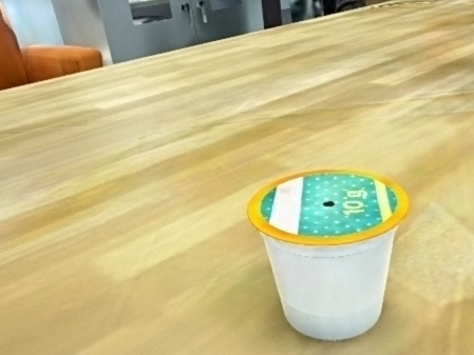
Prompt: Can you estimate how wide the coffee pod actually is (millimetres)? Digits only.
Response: 42

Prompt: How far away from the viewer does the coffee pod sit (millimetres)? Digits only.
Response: 144

